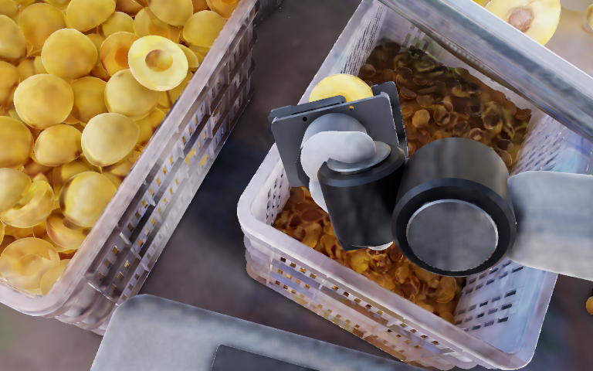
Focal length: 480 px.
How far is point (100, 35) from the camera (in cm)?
65.1
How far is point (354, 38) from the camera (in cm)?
66.9
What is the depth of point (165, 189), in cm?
66.4
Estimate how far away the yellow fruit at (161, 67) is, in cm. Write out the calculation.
Physical size: about 7.2 cm
Edges: (135, 41), (179, 84)
Apparent size = sqrt((179 - 135)^2 + (84 - 41)^2) = 62 px
Distance from the camera = focal length * physical size / apparent size = 480 * 7.2 / 62 = 55.7 cm
